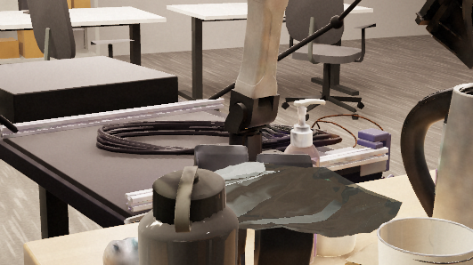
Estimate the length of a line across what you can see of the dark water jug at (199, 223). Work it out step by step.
Physical span ≈ 8.2 cm
Edges: (139, 223), (238, 223)
Span in the image = 238 − 139 = 99 px
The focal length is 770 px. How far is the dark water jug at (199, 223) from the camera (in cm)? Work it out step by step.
Depth = focal length × physical span / span in the image = 770 × 8.2 / 99 = 63.8 cm
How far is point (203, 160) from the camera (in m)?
0.857
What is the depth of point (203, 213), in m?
0.622
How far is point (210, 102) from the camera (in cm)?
196.9
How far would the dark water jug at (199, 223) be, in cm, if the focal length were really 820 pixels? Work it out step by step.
Depth = focal length × physical span / span in the image = 820 × 8.2 / 99 = 67.9 cm
